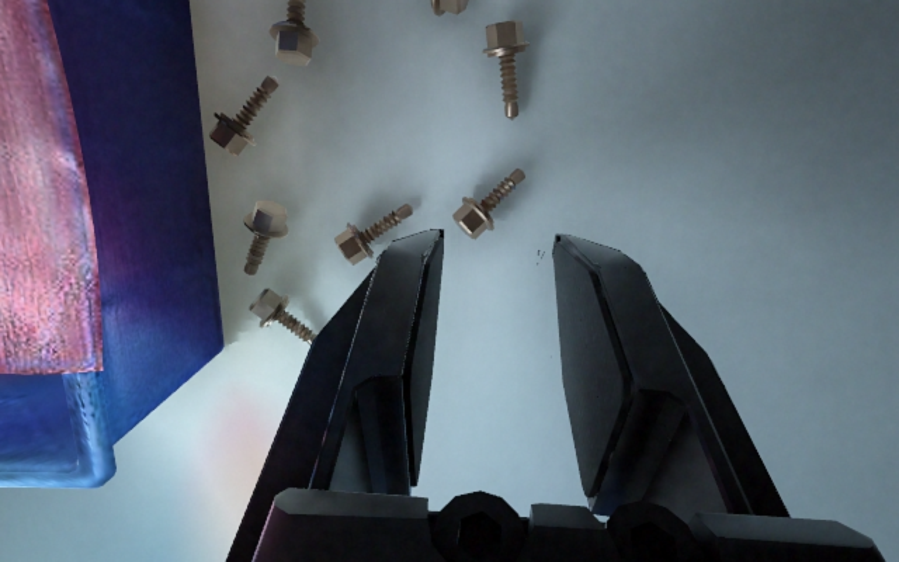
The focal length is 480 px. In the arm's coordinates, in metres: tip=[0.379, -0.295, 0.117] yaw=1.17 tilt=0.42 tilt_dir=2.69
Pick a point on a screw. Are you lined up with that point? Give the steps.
Screw: at (479, 217)
Spot straight below the gripper: (493, 228)
Error right in the image ≈ -0.004 m
Error up in the image ≈ 0.004 m
Image right, in the arm's axes = (cos(yaw), sin(yaw)) = (cos(1.17), sin(1.17)) = (0.390, 0.921)
Image up, in the arm's axes = (-sin(yaw), cos(yaw)) = (-0.921, 0.390)
Move = error right * image right + error up * image up = -0.004 * (0.390, 0.921) + 0.004 * (-0.921, 0.390) = (-0.005, -0.002) m
Goal = tip + move = (0.379, -0.295) + (-0.005, -0.002) = (0.374, -0.297) m
Length of the move = sqrt((-0.005)^2 + (-0.002)^2) = 0.005 m
Lined up (within 0.02 m)? 0.005 < 0.02, so yes
